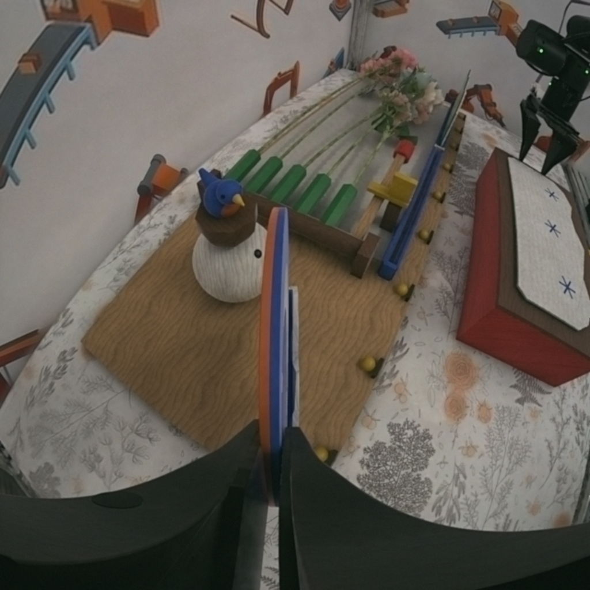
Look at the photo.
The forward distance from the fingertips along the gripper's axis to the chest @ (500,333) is 14cm.
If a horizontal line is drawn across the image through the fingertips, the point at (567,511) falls below it.
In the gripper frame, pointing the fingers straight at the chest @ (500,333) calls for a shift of 22cm to the right and 8cm down.
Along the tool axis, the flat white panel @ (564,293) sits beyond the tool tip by 14cm.
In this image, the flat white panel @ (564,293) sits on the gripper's right.
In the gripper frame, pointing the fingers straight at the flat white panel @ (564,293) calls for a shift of 30cm to the right and 3cm down.
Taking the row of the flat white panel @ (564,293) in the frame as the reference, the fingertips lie below it.
